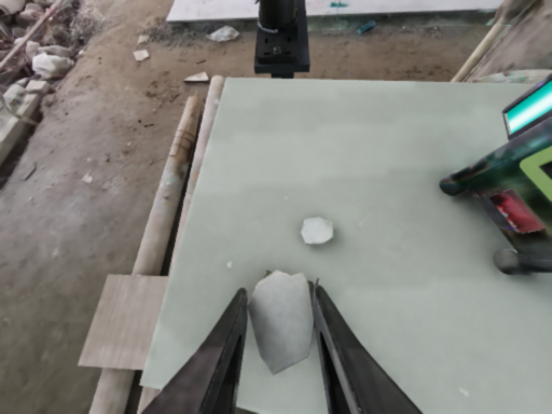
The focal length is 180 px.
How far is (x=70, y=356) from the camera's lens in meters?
0.44

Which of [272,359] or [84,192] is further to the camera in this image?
[84,192]

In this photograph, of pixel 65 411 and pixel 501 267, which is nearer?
pixel 501 267

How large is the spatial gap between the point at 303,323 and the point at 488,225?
0.522 ft

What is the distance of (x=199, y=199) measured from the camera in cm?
15.6

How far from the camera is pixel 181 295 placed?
130mm

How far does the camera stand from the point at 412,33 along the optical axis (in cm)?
82.2

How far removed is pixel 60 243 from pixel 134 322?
15.80 inches

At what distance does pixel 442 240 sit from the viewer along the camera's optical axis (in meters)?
0.13

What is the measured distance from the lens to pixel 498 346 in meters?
0.11

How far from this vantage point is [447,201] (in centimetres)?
14.5

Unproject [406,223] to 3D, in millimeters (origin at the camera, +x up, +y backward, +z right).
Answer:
(-13, -140, 101)

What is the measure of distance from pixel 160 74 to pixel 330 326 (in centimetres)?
109.4

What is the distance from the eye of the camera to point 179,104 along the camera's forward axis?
0.73m

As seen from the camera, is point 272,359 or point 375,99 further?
point 375,99

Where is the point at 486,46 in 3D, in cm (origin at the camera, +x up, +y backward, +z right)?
(44.7, -50.8, 58.9)

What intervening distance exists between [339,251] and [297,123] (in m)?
0.13
